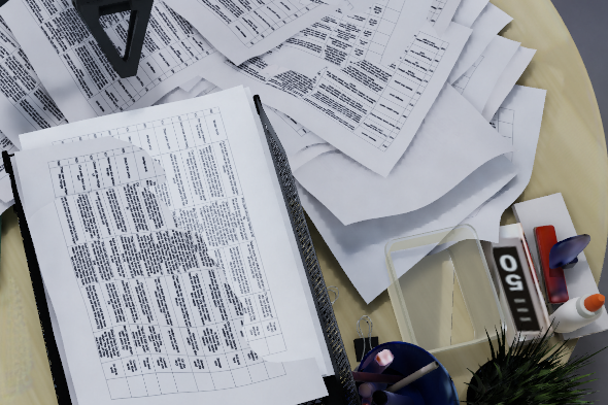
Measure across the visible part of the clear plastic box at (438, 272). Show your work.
True span ~ 11.5 cm
Edge pixels: (428, 232), (457, 348)
Span in the image = sqrt((457 - 428)**2 + (348 - 232)**2) = 120 px
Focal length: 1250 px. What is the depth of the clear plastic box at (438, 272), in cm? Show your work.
Distance = focal length * true span / span in the image = 1250 * 11.5 / 120 = 119.8 cm
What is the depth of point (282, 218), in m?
1.141
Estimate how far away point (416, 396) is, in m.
1.231
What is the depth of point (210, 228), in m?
1.136
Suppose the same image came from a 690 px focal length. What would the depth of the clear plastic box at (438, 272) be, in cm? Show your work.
Distance = focal length * true span / span in the image = 690 * 11.5 / 120 = 66.1 cm
